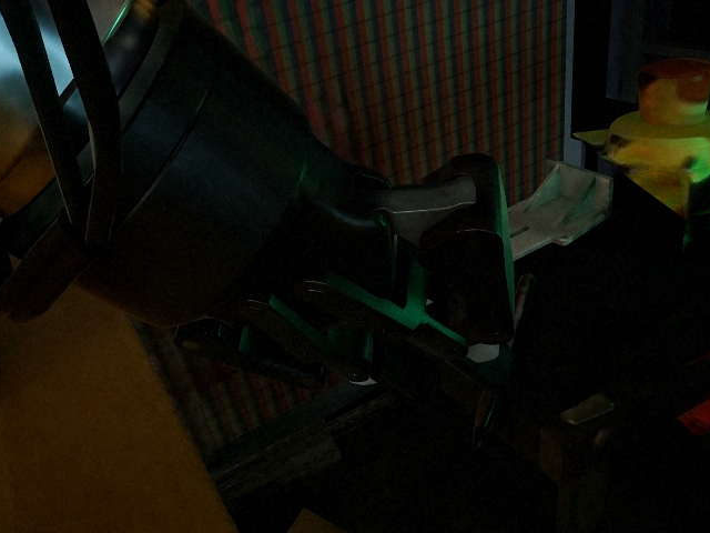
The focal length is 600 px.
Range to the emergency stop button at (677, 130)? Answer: 0.347 meters
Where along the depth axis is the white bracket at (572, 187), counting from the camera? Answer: 0.423 meters
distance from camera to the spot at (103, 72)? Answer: 0.072 meters
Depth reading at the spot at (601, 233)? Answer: 0.395 meters
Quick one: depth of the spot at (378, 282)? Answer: 0.170 meters
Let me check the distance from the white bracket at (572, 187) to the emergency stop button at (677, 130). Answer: 0.085 meters
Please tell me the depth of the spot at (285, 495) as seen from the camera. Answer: 1.244 meters
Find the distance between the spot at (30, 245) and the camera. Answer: 0.126 meters
